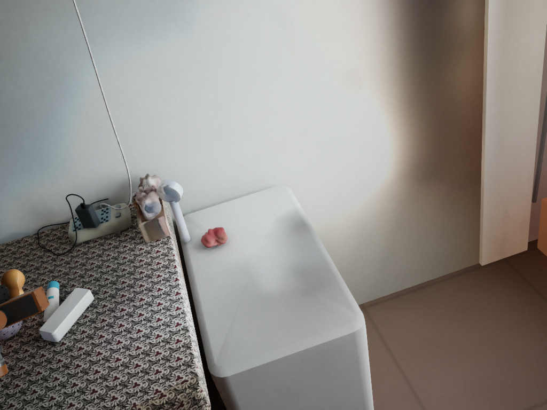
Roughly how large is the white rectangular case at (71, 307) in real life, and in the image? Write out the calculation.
Physical span ≈ 14.7 cm
Edges: (45, 339), (88, 289)
Apparent span = sqrt((88 - 45)^2 + (339 - 289)^2) = 66 px
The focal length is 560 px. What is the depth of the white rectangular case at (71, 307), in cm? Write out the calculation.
Distance from the camera = focal length * physical span / apparent span = 560 * 14.7 / 66 = 124.7 cm
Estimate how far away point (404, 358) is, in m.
1.928
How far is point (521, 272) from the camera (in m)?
2.142
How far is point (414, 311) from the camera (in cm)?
208.9
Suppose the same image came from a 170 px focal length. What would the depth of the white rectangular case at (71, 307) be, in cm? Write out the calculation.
Distance from the camera = focal length * physical span / apparent span = 170 * 14.7 / 66 = 37.9 cm
